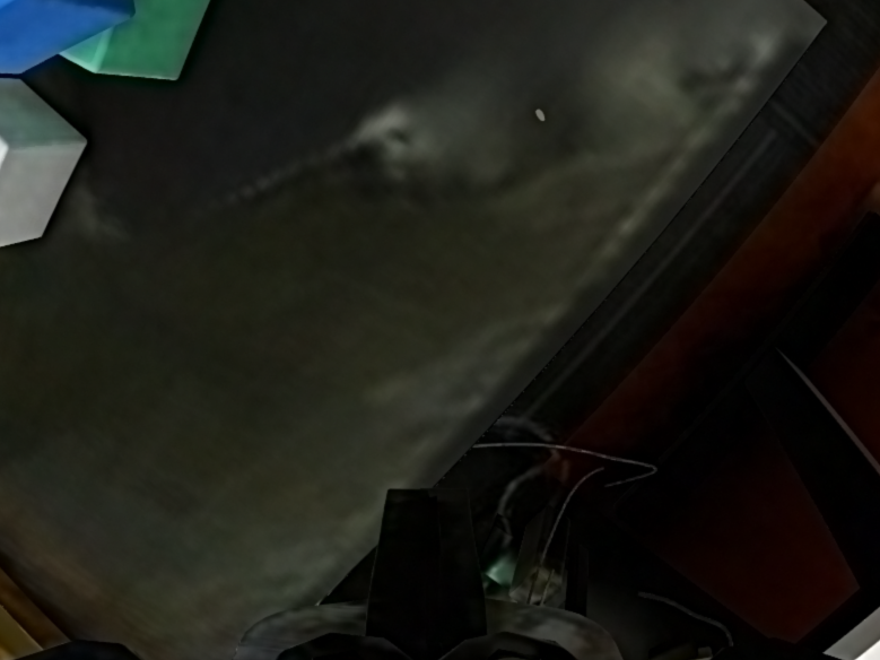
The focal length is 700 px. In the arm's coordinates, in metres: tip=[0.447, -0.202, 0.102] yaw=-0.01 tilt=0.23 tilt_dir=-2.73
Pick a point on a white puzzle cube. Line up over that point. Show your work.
White puzzle cube: pixel (0, 177)
Going straight down, the gripper lands at: (526, 290)
Offset right in the image ≈ -0.194 m
Offset up in the image ≈ 0.045 m
Image right, in the arm's axes = (cos(yaw), sin(yaw)) = (cos(-0.01), sin(-0.01)) = (1.000, -0.010)
Image up, in the arm's axes = (-sin(yaw), cos(yaw)) = (0.010, 1.000)
Move = offset right × image right + offset up × image up = -0.194 × (1.000, -0.010) + 0.045 × (0.010, 1.000) = (-0.194, 0.047) m
Target = tip + move = (0.447, -0.202) + (-0.194, 0.047) = (0.253, -0.155) m
Distance to move = √((-0.194)² + 0.047²) = 0.200 m
Lined up before moving (within 0.02 m)? 0.200 ≥ 0.02, so no
